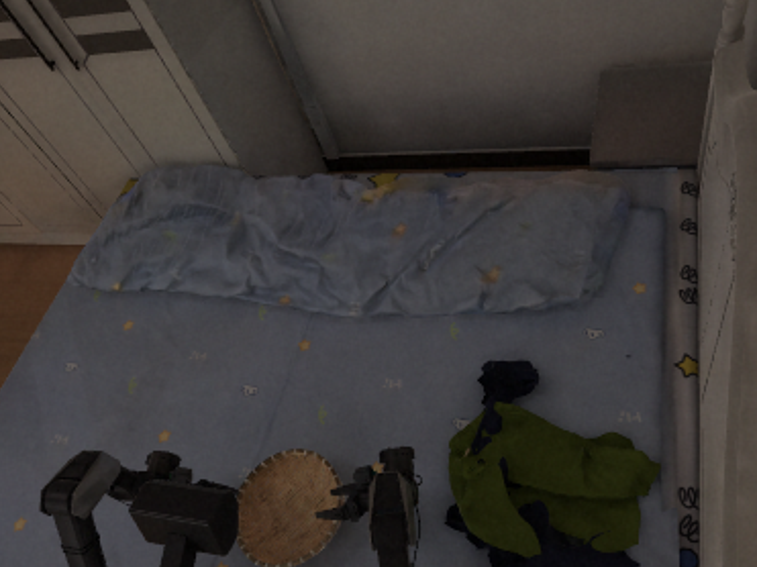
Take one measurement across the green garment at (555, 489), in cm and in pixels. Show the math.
True size ~ 44.0 cm
Opposite edges: (449, 461), (640, 513)
Size in pixels = sqrt((640 - 449)**2 + (513 - 461)**2) = 198 px
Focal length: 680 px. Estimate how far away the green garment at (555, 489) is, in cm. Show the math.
Depth = focal length * true size / size in pixels = 680 * 44.0 / 198 = 151.1 cm
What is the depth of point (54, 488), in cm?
126.7
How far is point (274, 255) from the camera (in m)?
2.074
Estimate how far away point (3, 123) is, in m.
2.441
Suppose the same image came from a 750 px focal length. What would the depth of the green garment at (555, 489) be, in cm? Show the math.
Depth = focal length * true size / size in pixels = 750 * 44.0 / 198 = 166.7 cm
